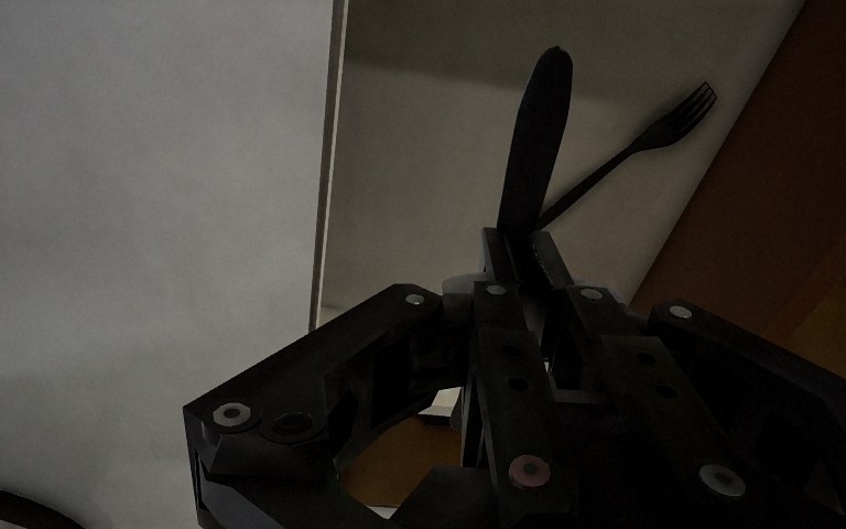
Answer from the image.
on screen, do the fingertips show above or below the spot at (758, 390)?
Above.
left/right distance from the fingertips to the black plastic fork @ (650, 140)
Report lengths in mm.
Right: 120 mm.
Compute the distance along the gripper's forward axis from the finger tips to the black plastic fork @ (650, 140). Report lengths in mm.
210 mm.
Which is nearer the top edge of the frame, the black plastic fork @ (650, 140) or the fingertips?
The black plastic fork @ (650, 140).
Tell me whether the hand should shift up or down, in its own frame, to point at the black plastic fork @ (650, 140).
Down.
